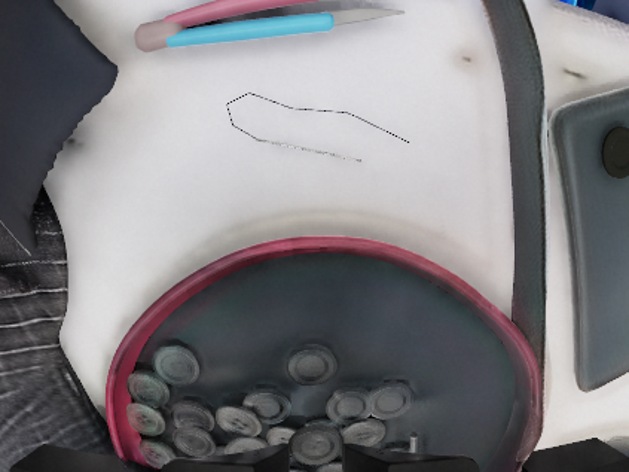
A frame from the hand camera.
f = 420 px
Q: Is the dark rounded slab at pixel (614, 238) nearer to the camera than the spot at pixel (616, 419), or the other way round?
A: The dark rounded slab at pixel (614, 238) is closer.
Q: If I drew a straight line from the round dark grey tray at pixel (268, 294) to the black strap at pixel (516, 60), how long would it be? No need to be exact.
A: Around 15cm, point to point.
Q: Give me the range from the camera to the black strap at pixel (516, 60). No need to be exact.
A: Its depth is about 15cm.
Q: Which of the round dark grey tray at pixel (268, 294) and the spot at pixel (365, 3) is at the front, depth-wise?
A: Pretty sure it's the spot at pixel (365, 3).
Q: distance camera the dark button at pixel (311, 448)
No need to be exact.
A: Somewhere near 17cm.
Q: What depth would a depth sensor at the camera report for the spot at pixel (463, 317)? No need to be exact.
A: 19cm.
Q: What is the depth value of the spot at pixel (418, 323)? No need to be exact.
A: It's 19cm away.
Q: Find the distance between the dark button at pixel (311, 448) and the dark rounded slab at pixel (614, 238). No need to be exact.
A: The distance is about 18cm.
